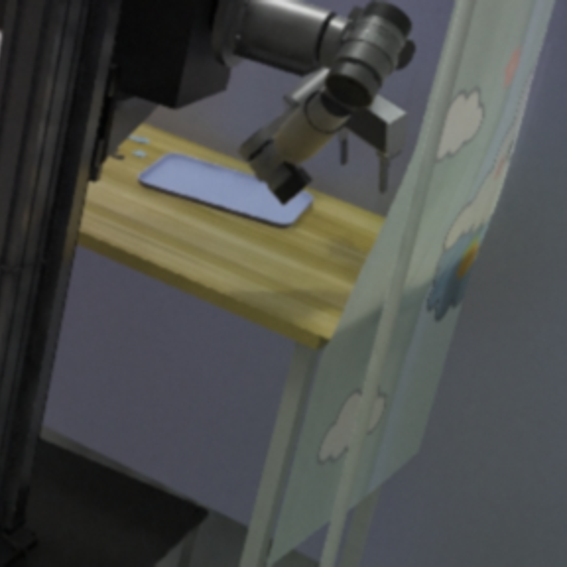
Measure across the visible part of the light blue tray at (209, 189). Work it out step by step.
True size ≈ 29.7 cm
Edge pixels: (149, 166), (302, 213)
Size in the image = sqrt((302 - 149)^2 + (213 - 166)^2) = 160 px
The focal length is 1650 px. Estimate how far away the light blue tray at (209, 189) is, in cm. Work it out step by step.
Depth = focal length * true size / size in the image = 1650 * 29.7 / 160 = 306.3 cm
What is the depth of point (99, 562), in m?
2.586
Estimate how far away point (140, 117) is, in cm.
244.0
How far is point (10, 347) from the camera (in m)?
2.364
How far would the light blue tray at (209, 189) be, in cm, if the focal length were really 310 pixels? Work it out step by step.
Depth = focal length * true size / size in the image = 310 * 29.7 / 160 = 57.5 cm
